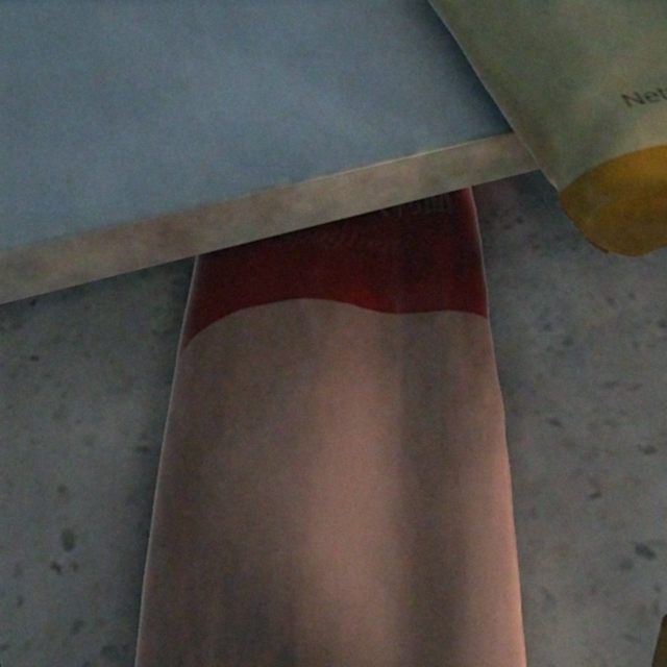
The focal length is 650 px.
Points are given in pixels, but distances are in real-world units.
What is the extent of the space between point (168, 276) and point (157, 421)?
0.157 feet

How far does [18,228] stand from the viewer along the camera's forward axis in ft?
0.395

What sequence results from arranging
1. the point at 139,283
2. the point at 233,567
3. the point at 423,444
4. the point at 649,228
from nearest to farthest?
the point at 649,228
the point at 233,567
the point at 423,444
the point at 139,283

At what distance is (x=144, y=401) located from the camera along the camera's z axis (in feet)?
0.572

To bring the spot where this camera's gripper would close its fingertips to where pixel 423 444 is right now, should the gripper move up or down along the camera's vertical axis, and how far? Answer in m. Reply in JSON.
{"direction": "up", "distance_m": 0.020}

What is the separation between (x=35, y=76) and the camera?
0.143m

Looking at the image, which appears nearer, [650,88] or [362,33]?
[650,88]

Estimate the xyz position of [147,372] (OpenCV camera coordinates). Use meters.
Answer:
(-0.051, 0.011, 0.179)

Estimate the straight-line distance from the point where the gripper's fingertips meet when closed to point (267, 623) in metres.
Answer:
0.032

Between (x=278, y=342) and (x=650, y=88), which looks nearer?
(x=650, y=88)

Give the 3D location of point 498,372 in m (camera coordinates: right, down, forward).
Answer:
(0.046, 0.011, 0.179)

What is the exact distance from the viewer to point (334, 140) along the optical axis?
133mm

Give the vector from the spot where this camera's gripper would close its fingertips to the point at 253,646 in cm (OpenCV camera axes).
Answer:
(-1.4, 1.2, 2.6)

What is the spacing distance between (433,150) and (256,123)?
0.037 meters

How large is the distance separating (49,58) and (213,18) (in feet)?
0.126

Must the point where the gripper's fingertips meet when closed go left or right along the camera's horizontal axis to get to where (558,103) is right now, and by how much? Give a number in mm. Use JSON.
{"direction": "right", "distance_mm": 39}

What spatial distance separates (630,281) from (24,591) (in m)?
0.183

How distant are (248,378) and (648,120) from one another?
95mm

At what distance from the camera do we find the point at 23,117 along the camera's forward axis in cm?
13.6

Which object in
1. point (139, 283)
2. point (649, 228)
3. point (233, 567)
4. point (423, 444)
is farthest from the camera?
point (139, 283)

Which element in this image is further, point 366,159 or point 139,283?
point 139,283

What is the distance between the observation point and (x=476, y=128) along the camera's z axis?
5.30 inches

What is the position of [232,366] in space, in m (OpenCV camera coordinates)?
(-0.024, 0.008, 0.152)

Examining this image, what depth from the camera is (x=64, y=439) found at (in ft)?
0.553

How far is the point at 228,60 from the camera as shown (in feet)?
0.479

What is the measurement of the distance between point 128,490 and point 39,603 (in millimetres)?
31

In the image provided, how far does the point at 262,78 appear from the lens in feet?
0.469
